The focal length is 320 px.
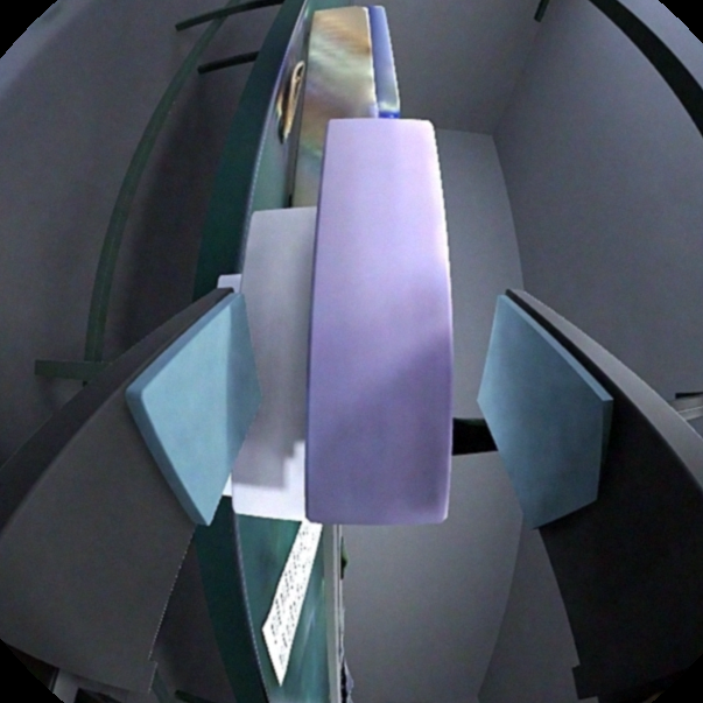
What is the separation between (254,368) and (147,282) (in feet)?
3.941

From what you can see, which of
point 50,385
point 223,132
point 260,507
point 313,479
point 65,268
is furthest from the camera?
point 223,132

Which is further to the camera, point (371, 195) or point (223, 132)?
point (223, 132)

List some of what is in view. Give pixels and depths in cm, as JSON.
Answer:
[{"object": "blue scale platform", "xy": [382, 53], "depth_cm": 23.3}, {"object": "tan rubber bands", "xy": [292, 96], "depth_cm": 20.9}, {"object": "pack", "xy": [374, 283], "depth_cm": 6.6}, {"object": "white paper sheet", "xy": [297, 569], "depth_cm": 28.0}]

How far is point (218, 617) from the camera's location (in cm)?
15.0

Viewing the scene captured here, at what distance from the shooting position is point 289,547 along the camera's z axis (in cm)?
26.5

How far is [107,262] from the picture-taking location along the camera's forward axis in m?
0.563

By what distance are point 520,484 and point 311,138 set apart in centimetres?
30.3

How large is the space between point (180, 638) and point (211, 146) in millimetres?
2386

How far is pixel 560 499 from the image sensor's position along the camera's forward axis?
36 mm

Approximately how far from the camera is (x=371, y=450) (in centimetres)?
6.1

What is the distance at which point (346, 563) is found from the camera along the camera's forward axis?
2.655ft

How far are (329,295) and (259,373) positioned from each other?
4.1cm

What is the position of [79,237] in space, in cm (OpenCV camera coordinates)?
(-77.5, -32.1, 62.7)

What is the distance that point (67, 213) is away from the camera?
559mm

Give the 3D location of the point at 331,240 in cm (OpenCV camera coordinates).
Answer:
(-0.4, -2.5, 6.8)

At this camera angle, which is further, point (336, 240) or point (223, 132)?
point (223, 132)

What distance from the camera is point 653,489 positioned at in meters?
0.020
